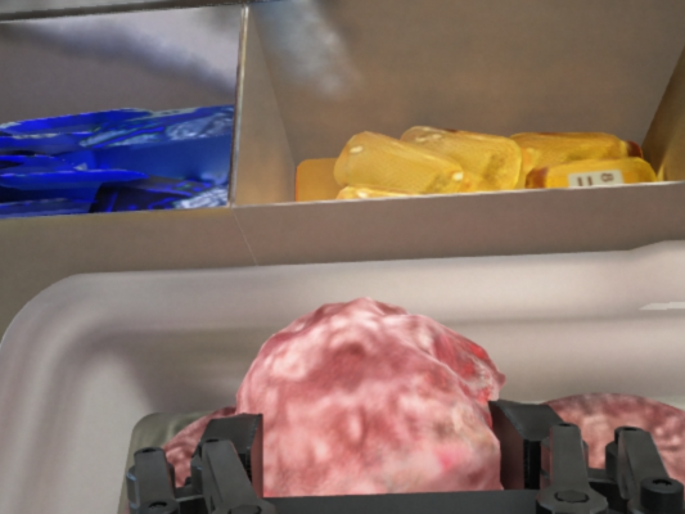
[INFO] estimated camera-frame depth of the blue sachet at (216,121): 36.0 centimetres
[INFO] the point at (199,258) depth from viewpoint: 33.0 centimetres
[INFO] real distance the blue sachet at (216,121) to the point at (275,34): 4.9 centimetres
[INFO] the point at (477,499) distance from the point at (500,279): 19.7 centimetres
